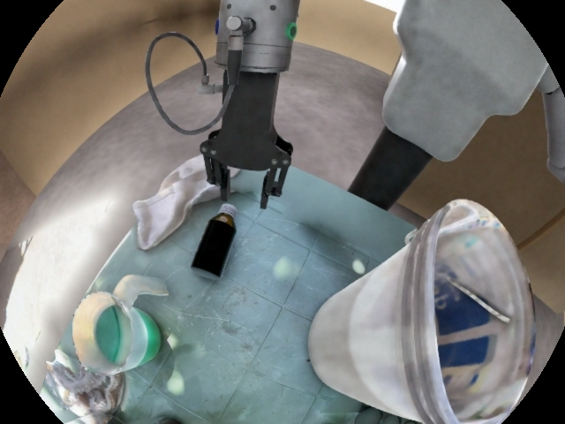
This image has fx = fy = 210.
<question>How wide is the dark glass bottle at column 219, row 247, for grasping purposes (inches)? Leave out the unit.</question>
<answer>1.9</answer>
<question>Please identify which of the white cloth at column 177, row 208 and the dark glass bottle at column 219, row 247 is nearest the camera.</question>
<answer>dark glass bottle</answer>
